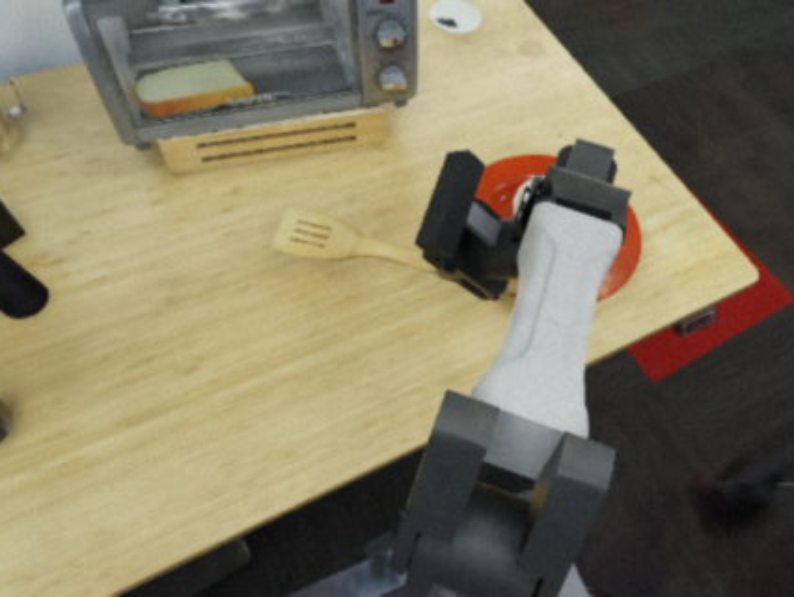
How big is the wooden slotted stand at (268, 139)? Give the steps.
True size ~ 29.7 cm
Endpoints: (164, 156), (385, 122)
Size in the image = sqrt((385 - 164)**2 + (156 - 122)**2) = 224 px
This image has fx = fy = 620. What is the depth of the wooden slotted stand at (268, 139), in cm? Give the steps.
Distance = focal length * true size / size in the image = 620 * 29.7 / 224 = 82.2 cm
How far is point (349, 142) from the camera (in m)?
0.89
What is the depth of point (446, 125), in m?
0.95
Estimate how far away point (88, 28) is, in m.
0.66
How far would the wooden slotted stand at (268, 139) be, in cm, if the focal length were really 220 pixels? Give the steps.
Distance = focal length * true size / size in the image = 220 * 29.7 / 224 = 29.2 cm
